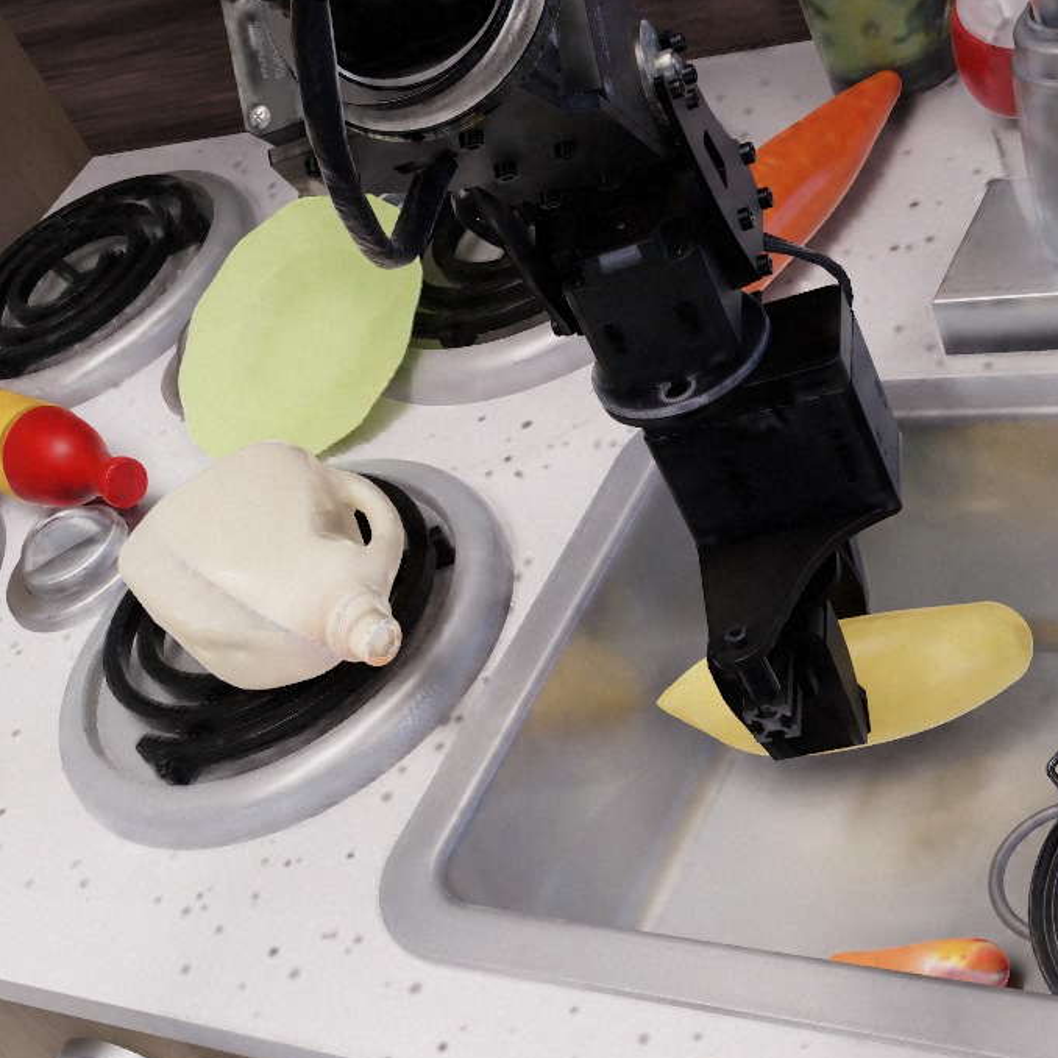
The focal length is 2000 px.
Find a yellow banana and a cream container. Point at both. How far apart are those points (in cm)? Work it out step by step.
Yellow banana: at (966, 653), depth ≈ 47.5 cm
Cream container: at (205, 557), depth ≈ 50.8 cm
Gap in the image plane ≈ 18.6 cm
Depth gap = 50.8 - 47.5 = 3.3 cm
Straight-line distance = √(gap in the image plane² + depth gap²) = √(18.6² + 3.3²) = 18.9 cm
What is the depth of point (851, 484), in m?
0.432
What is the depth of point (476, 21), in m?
0.308
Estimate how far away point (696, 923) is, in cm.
51.1
